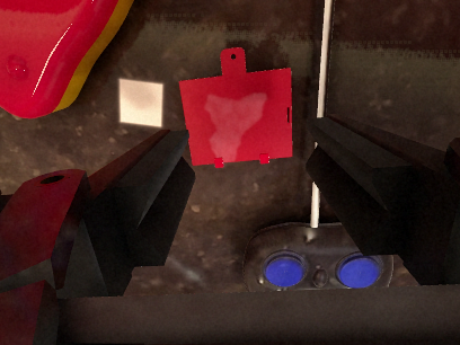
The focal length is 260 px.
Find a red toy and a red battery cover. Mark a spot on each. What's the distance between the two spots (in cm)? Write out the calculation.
Red toy: pixel (33, 40), depth: about 10.7 cm
Red battery cover: pixel (251, 120), depth: about 14.2 cm
Offset across the image: about 9.7 cm
Depth offset = 14.2 - 10.7 = 3.5 cm
Total distance = sqrt(offset across the image^2 + depth offset^2) = sqrt(9.7^2 + 3.5^2) = 10.3 cm
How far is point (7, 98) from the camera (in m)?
0.117
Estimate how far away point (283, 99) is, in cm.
13.7
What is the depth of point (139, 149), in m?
0.081
